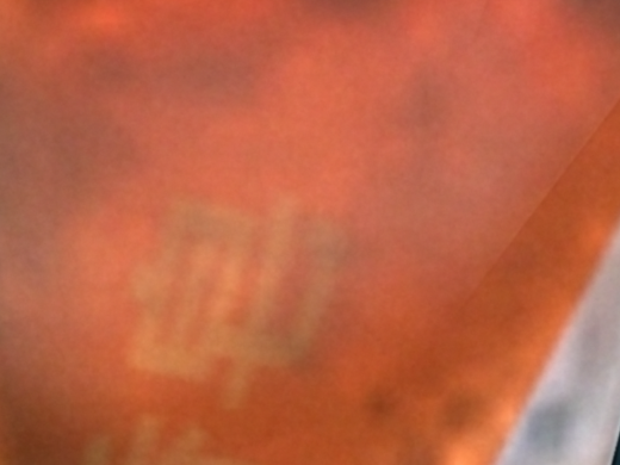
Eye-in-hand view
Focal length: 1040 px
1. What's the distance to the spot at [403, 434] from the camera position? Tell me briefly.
Somewhere near 74 mm.
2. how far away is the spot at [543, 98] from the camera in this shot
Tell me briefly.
61 mm or so.
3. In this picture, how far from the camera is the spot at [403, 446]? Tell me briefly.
Roughly 75 mm.
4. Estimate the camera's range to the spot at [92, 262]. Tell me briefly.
It's roughly 68 mm from the lens.
